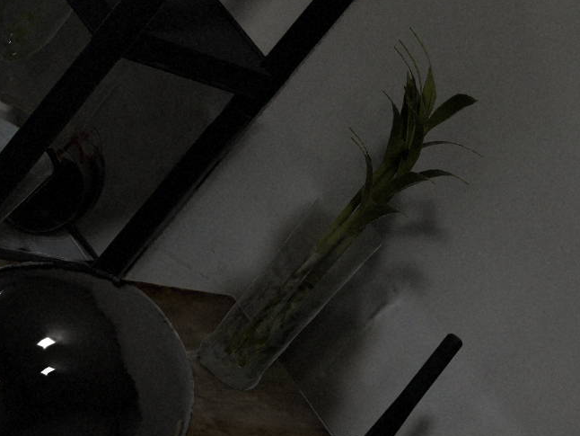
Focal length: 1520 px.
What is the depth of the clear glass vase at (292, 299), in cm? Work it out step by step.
True span ≈ 7.2 cm
Endpoints: (261, 271), (313, 318)
Span in the image = √((313 − 261)² + (318 − 271)²) = 70 px
Distance = focal length × true span / span in the image = 1520 × 7.2 / 70 = 156.3 cm
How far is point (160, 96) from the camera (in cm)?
183.9
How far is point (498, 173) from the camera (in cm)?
157.8
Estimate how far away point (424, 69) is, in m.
1.64
